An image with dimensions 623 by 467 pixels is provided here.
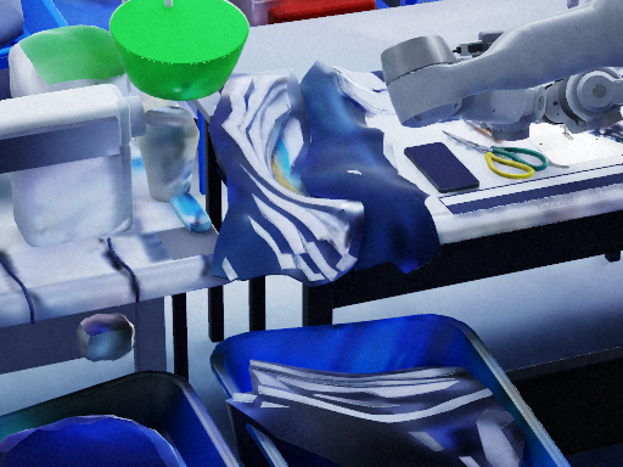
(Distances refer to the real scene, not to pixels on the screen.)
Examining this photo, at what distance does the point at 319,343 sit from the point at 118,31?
0.605 meters

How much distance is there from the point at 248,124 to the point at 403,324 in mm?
445

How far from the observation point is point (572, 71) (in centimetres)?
278.7

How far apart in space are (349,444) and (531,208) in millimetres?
561

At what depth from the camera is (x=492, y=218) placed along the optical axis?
131.32 inches

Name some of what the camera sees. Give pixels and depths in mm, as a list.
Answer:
- bright green tapered disc (170, 60): 3283 mm
- dark rectangular slab (452, 175): 3423 mm

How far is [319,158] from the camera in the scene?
3437mm

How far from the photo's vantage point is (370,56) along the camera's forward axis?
3919 millimetres

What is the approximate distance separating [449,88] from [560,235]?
3.597 ft

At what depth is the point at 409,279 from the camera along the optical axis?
369.2 centimetres

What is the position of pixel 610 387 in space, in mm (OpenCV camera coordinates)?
(580, 299, 3985)

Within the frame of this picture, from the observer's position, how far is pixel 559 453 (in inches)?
121.22

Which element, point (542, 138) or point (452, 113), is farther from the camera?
point (542, 138)

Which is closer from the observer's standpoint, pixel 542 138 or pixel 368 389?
pixel 368 389

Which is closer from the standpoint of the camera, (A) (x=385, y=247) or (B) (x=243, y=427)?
(B) (x=243, y=427)

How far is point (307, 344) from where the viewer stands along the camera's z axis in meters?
3.284

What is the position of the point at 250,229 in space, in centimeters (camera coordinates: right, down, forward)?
(-9.6, -0.7, 321.6)

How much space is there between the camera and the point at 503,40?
2768 millimetres
